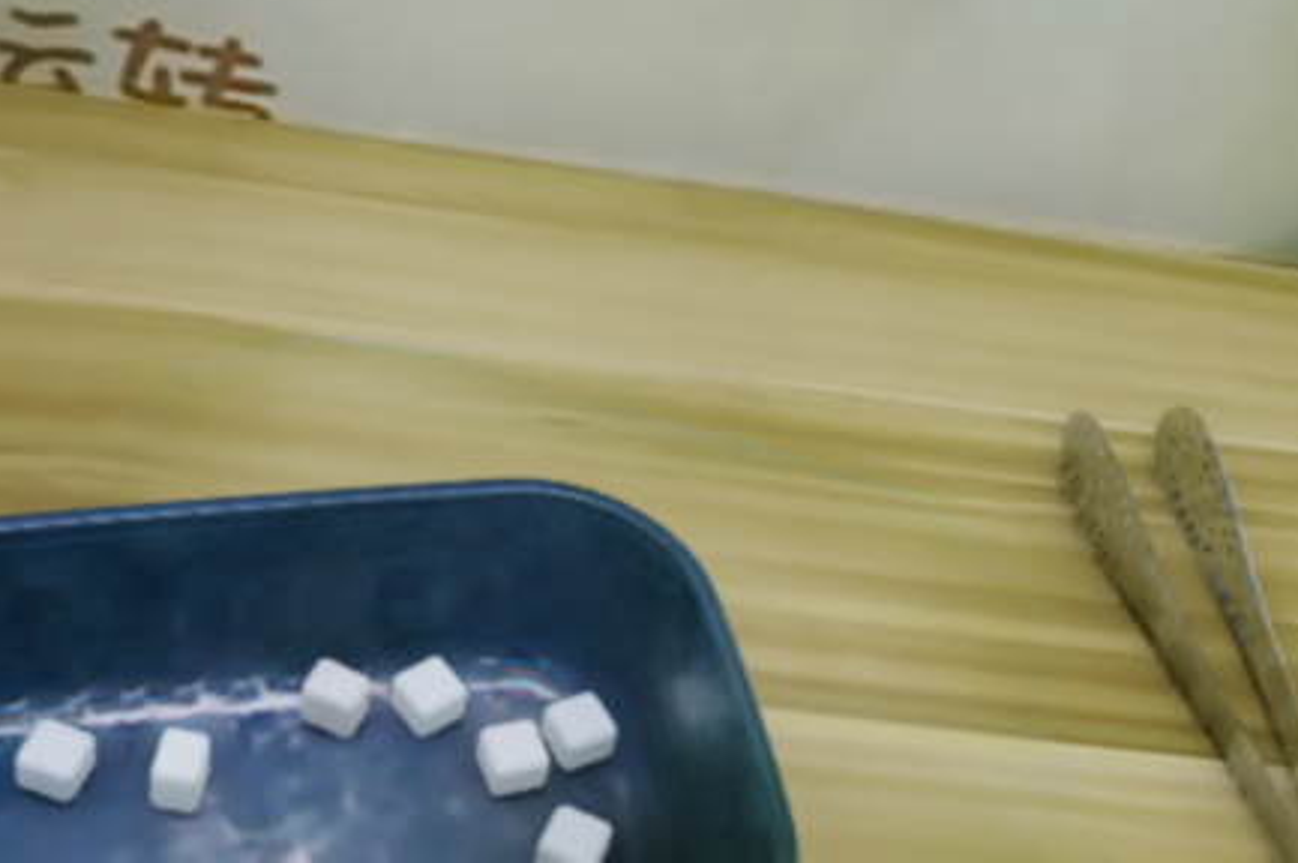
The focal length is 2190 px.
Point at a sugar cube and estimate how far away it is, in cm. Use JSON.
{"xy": [184, 762], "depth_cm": 56.6}
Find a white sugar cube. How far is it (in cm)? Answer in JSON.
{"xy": [346, 708], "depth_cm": 58.9}
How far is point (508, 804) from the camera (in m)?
0.59
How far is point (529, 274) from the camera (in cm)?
76.0
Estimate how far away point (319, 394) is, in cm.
70.0
